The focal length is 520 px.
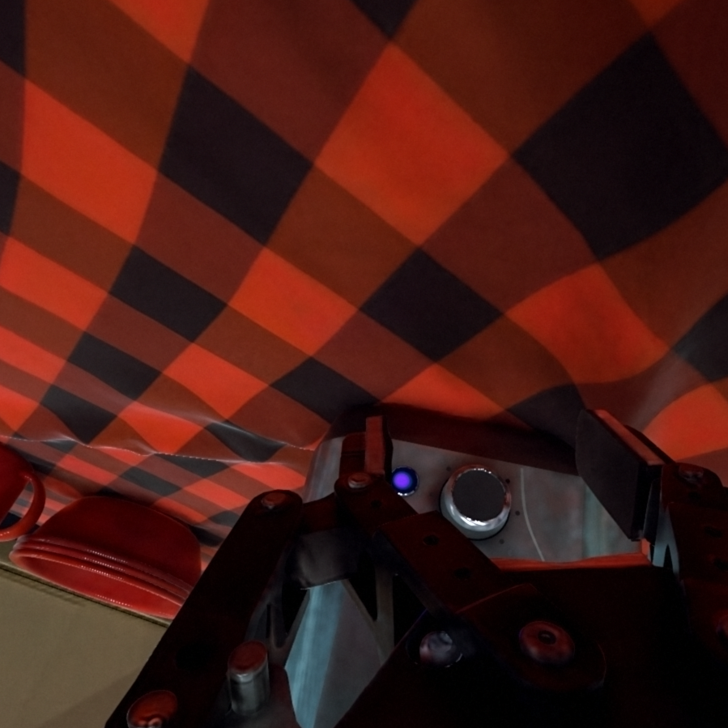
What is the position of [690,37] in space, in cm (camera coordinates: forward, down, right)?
(9.9, -6.3, 6.4)

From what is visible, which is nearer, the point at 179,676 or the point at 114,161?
the point at 179,676

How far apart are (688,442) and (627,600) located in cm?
15.9

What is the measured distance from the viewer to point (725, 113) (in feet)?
0.350

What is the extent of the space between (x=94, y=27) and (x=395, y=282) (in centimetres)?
10.9

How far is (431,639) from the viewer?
0.079m

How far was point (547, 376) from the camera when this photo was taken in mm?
200

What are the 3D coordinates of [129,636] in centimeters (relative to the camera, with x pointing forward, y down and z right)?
(100.2, 51.0, -43.8)

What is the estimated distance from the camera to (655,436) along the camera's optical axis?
0.207 metres

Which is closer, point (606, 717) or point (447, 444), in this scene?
point (606, 717)

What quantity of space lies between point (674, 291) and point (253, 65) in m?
0.127

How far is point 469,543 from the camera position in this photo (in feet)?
0.290

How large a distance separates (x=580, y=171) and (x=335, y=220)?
0.073m

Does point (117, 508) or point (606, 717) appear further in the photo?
point (117, 508)

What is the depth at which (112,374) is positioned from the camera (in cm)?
28.3

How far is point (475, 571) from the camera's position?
0.082 m

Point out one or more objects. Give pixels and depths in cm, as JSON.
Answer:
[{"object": "red bowl", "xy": [83, 529], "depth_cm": 41.7}]

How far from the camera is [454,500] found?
192 mm
